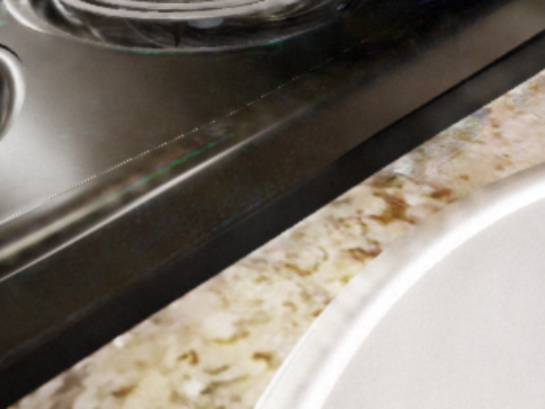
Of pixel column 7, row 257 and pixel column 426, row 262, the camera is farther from pixel column 7, row 257.
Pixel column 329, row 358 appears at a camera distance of 91 millimetres.
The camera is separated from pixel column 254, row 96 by 313 millimetres.
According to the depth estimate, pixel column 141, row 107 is 311 millimetres from the camera.
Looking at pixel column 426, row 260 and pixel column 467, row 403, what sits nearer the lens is pixel column 426, row 260.
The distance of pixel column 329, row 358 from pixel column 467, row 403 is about 61 millimetres.
